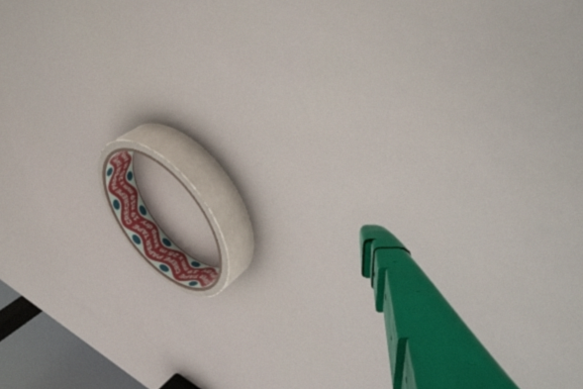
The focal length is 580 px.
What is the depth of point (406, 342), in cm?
10.8
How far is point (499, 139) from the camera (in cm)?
17.3
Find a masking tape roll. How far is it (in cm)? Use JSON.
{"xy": [193, 161], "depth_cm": 25.8}
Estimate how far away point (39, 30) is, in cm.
30.0
